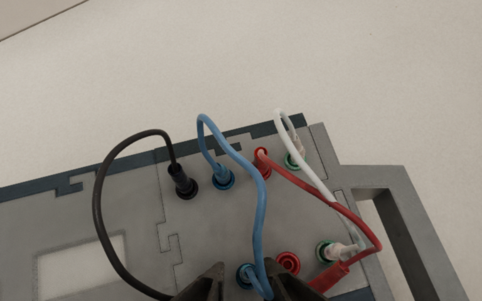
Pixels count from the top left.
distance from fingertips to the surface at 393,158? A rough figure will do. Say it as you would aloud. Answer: twenty-one centimetres
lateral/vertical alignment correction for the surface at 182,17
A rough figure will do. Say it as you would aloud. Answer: seven centimetres left, then thirteen centimetres up
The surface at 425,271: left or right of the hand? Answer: right
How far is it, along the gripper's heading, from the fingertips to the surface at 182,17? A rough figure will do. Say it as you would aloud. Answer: twenty-seven centimetres
